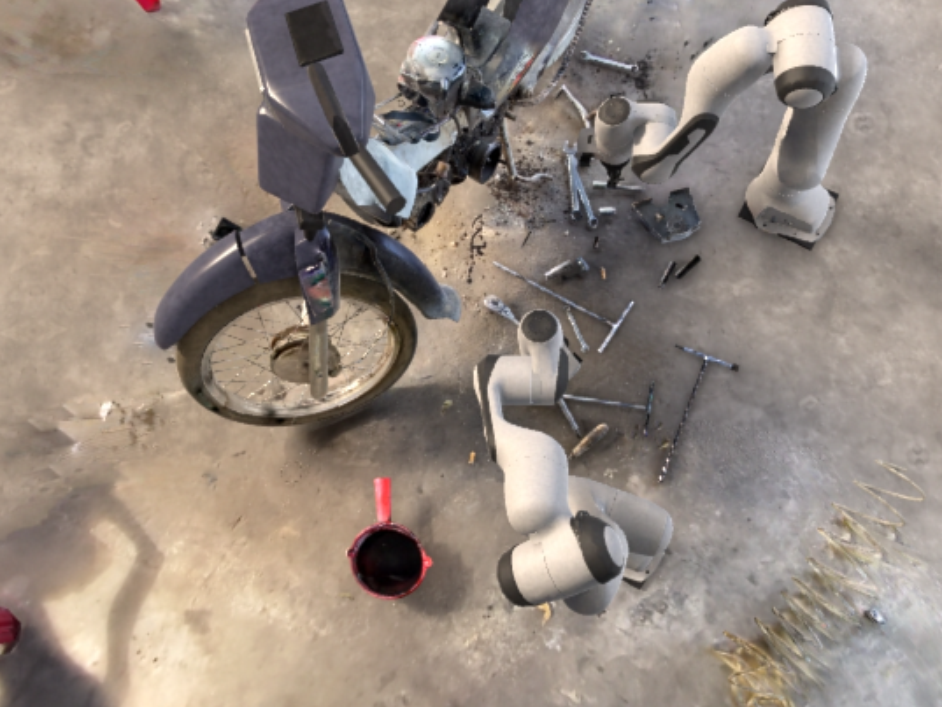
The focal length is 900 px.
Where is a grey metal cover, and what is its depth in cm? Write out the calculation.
Location: (644, 214)
Opposite edges: (642, 226), (696, 208)
Size in pixels = √((696 - 642)² + (226 - 208)²) = 57 px
Physical size ≈ 15.2 cm
Distance = focal length · physical size / size in pixels = 900 · 15.2 / 57 = 240.0 cm
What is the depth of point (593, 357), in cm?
223.1
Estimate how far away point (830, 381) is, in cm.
217.8
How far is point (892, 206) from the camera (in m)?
2.286
